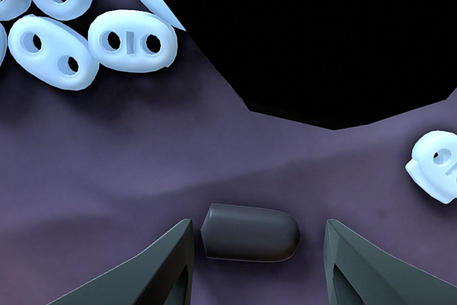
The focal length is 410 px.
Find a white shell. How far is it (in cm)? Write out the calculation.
Position in the image: (137, 24)
Opposite edges: (88, 39), (177, 43)
Apparent span = sqrt((177 - 88)**2 + (43 - 39)**2) = 89 px
True span ~ 2.2 cm
Depth = focal length * true span / apparent span = 410 * 2.2 / 89 = 10.1 cm
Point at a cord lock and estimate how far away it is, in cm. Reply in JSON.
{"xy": [425, 169], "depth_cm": 11.8}
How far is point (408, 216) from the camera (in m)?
0.131
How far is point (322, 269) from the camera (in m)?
0.138
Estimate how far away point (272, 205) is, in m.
0.129
